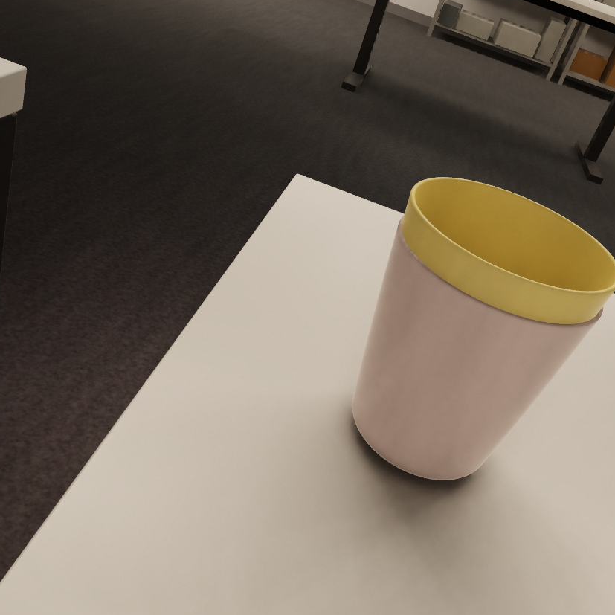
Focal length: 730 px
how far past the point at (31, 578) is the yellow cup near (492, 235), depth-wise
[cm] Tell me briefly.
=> 8 cm, approximately.
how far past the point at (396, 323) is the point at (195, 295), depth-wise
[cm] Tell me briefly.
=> 145 cm, approximately.
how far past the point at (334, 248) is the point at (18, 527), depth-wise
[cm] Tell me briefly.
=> 67 cm, approximately.
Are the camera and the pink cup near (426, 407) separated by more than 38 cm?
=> No.
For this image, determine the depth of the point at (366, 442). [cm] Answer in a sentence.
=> It's roughly 28 cm from the lens.
